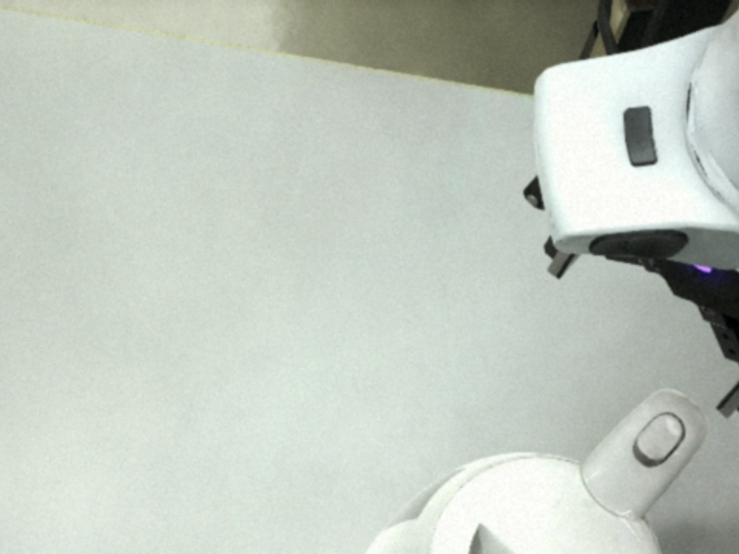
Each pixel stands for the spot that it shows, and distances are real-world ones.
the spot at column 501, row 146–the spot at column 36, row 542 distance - 36.8 cm
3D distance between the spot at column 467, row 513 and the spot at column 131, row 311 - 33.1 cm
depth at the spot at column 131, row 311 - 118.1 cm
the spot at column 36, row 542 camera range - 112.9 cm
